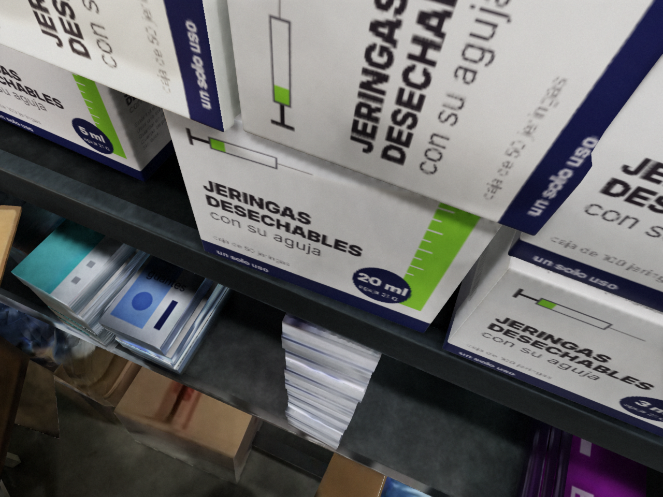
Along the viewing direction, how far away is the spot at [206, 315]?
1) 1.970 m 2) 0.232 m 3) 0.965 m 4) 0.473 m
3) 0.965 m
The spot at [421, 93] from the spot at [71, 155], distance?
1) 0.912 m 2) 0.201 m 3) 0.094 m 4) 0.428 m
4) 0.428 m
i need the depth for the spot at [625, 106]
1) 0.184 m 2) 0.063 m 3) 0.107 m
1) 0.184 m
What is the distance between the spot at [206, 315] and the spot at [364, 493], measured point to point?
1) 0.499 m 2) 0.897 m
1) 0.499 m
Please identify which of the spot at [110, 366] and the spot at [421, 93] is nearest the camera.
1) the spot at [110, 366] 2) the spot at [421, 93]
2) the spot at [421, 93]
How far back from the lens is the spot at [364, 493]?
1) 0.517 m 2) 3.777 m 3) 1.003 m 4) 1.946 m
3) 1.003 m
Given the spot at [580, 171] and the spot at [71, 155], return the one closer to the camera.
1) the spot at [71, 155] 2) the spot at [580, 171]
2) the spot at [580, 171]
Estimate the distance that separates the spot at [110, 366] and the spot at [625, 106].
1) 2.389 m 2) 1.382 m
2) 1.382 m
